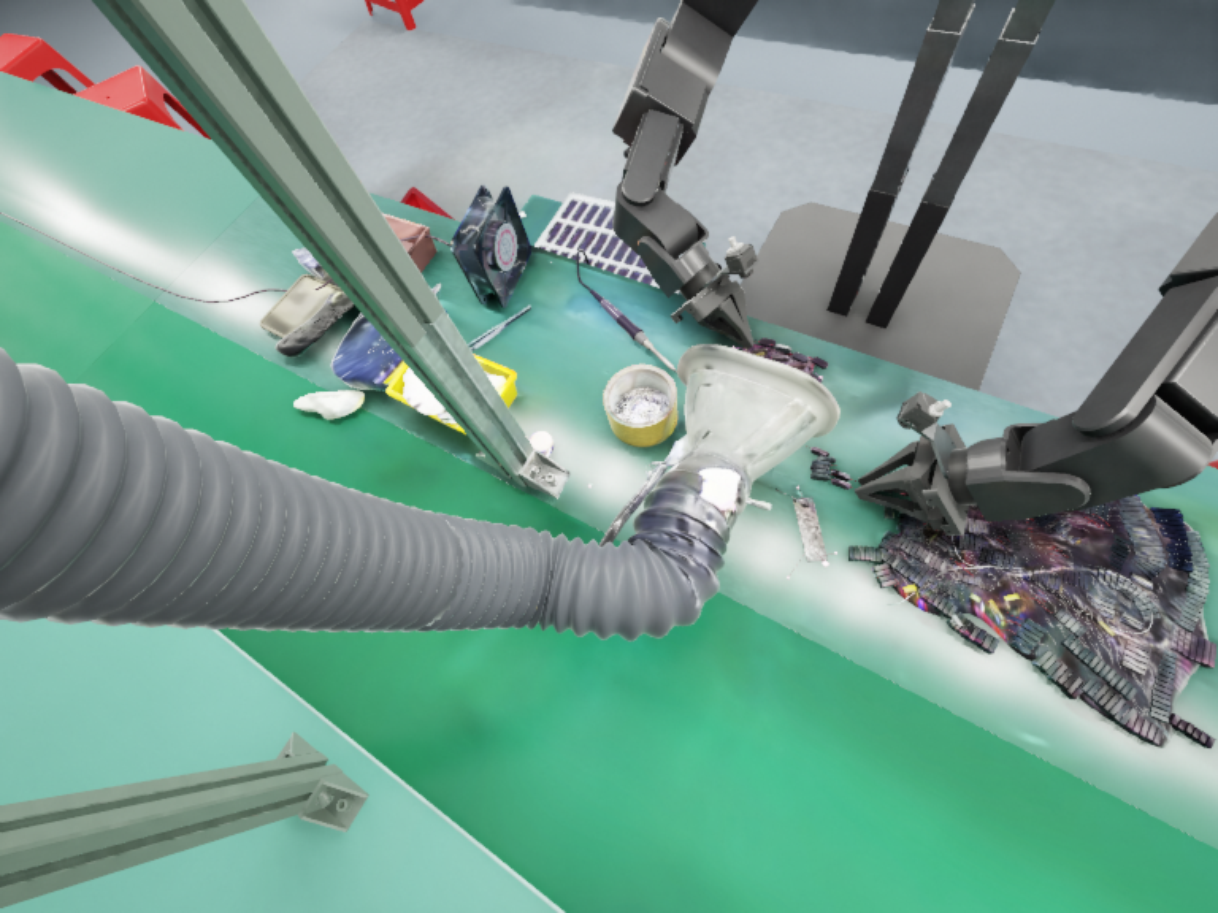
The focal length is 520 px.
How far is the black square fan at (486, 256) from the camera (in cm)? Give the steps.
True span ~ 14.2 cm
Edge pixels: (471, 288), (514, 201)
Apparent span = sqrt((514 - 471)**2 + (288 - 201)**2) = 97 px
Depth = focal length * true span / apparent span = 520 * 14.2 / 97 = 76.1 cm
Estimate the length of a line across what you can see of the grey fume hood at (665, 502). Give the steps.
True span ~ 38.3 cm
Edge pixels: (474, 630), (830, 393)
Apparent span = sqrt((830 - 474)**2 + (630 - 393)**2) = 428 px
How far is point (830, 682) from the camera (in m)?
0.538
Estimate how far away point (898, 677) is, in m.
0.530
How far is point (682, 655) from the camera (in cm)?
57.0
